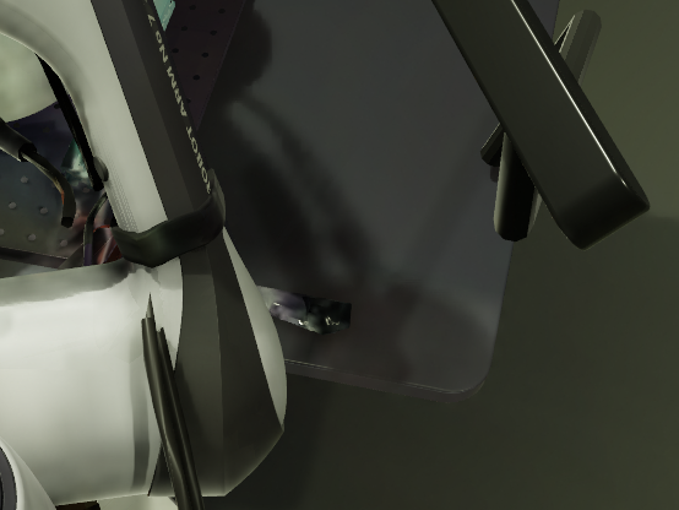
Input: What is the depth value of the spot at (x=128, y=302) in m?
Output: Around 0.511 m.
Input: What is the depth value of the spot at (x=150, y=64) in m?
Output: Around 0.477 m.
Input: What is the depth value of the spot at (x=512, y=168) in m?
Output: Around 0.645 m.
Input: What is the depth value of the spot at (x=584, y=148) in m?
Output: Around 0.554 m.
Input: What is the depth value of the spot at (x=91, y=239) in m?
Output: Around 0.923 m.
